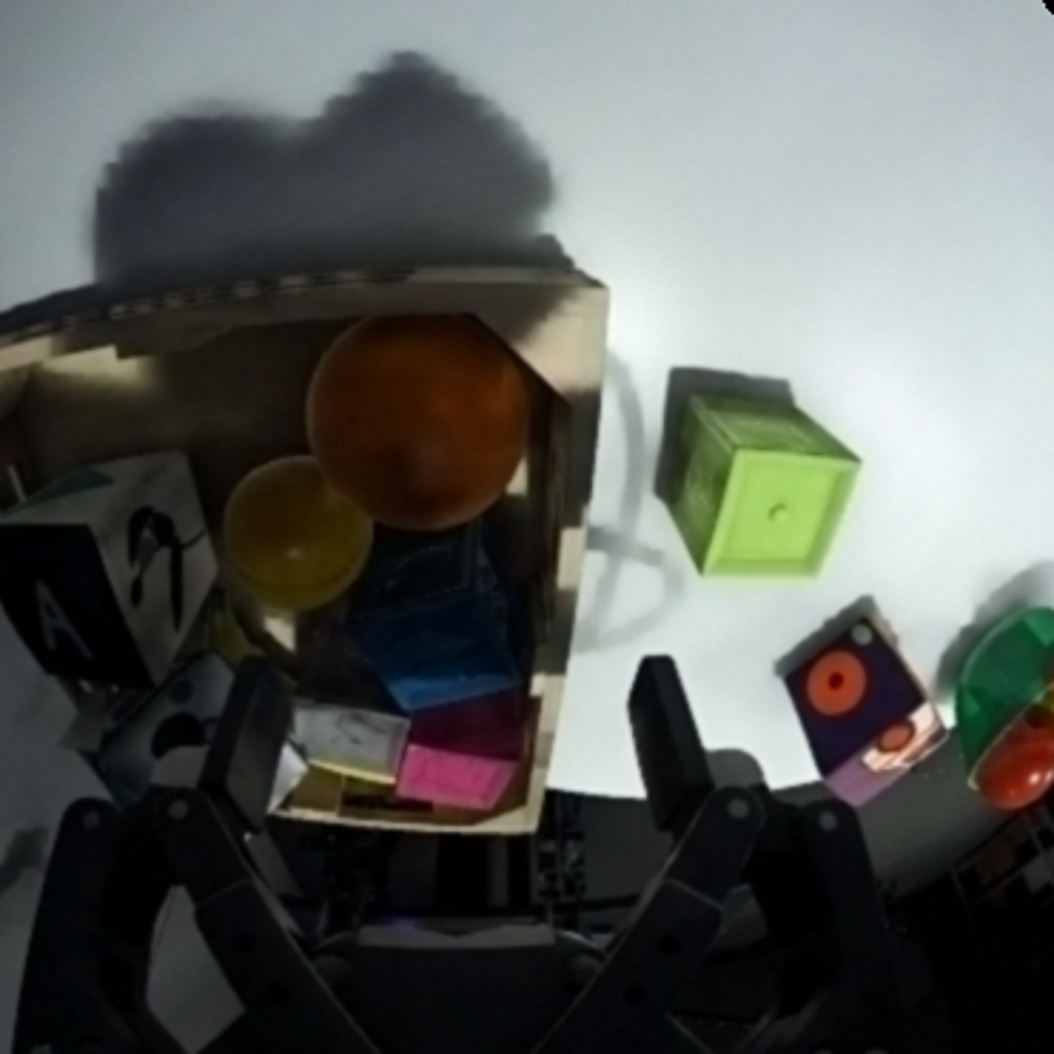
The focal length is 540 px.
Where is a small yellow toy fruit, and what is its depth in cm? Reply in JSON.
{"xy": [291, 517], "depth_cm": 17.4}
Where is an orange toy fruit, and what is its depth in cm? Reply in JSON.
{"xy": [385, 383], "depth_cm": 13.7}
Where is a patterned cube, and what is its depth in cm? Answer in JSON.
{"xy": [78, 574], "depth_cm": 15.8}
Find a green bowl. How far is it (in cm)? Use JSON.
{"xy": [1044, 648], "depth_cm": 20.5}
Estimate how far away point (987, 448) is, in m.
0.197
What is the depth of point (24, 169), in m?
0.144
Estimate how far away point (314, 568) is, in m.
0.182
